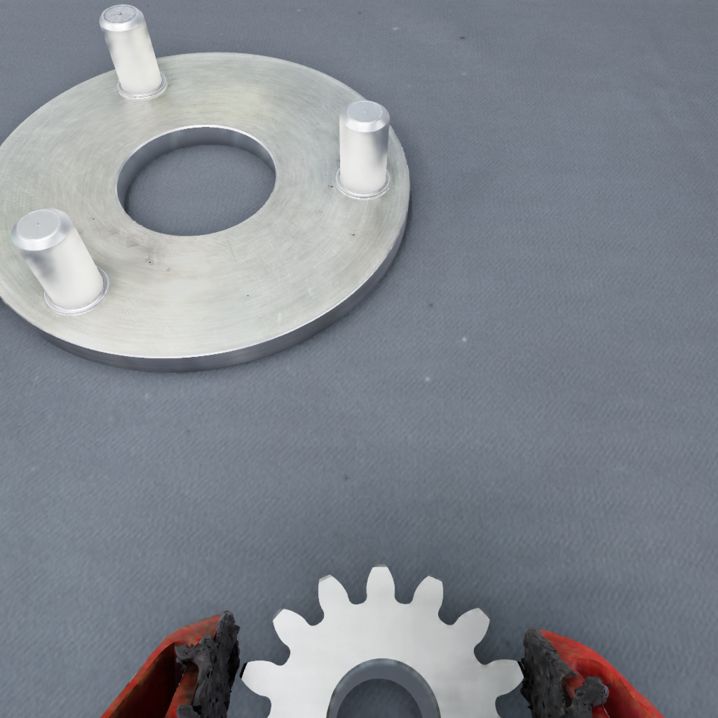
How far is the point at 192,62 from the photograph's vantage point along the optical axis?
229 mm

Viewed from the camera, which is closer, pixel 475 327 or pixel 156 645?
pixel 156 645

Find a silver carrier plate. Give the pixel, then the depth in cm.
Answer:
(325, 253), 18.0 cm

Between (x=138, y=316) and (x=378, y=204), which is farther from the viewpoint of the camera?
(x=378, y=204)

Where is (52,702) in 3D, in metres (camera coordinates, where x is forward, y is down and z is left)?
(0.126, 0.071, 0.063)

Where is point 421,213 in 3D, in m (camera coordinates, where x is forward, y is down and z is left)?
(0.201, -0.048, -0.021)

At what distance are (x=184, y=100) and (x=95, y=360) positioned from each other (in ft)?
0.345

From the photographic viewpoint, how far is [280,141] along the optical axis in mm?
206

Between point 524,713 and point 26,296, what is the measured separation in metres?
0.162

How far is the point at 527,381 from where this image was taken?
16.8cm

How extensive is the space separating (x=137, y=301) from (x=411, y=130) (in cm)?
11.8

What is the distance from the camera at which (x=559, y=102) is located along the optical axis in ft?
0.762

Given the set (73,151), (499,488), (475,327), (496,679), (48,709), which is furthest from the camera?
(73,151)

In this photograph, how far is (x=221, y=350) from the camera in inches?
6.37

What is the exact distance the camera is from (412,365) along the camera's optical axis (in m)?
0.170

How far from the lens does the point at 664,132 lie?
0.735 feet

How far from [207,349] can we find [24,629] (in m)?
0.075

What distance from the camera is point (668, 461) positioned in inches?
6.13
